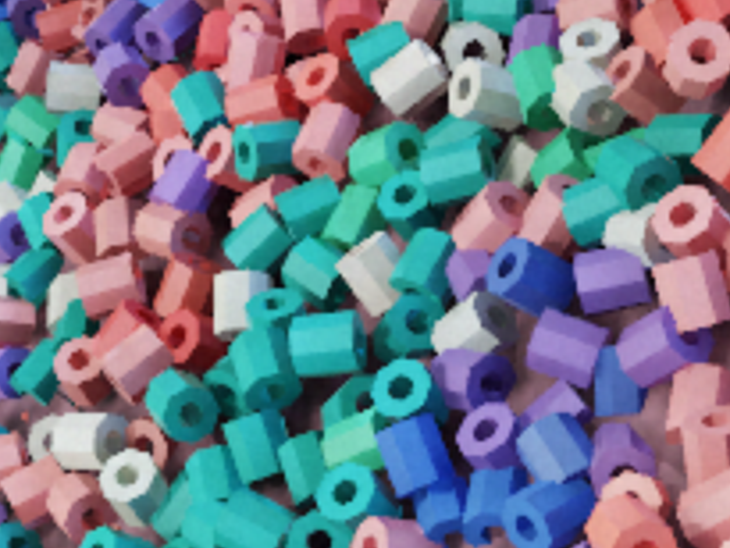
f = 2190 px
(1) Need depth of the surface at (357,48) from the camera.
a. 34.9 cm
b. 20.1 cm
Solution: b.
(2) How far back from the lens is the surface at (496,169)?
a. 34.1 cm
b. 106.9 cm
c. 60.4 cm
d. 19.3 cm
Solution: d.
(3) Camera distance of the surface at (126,325)?
a. 11.9 cm
b. 20.2 cm
c. 7.0 cm
Solution: b.
(4) Identify whichever of the surface at (55,193) and the surface at (617,396) lies farther from the camera.
a. the surface at (617,396)
b. the surface at (55,193)
Solution: b.
(5) distance from camera to the surface at (550,129)?
a. 19.1 cm
b. 39.2 cm
Solution: a.
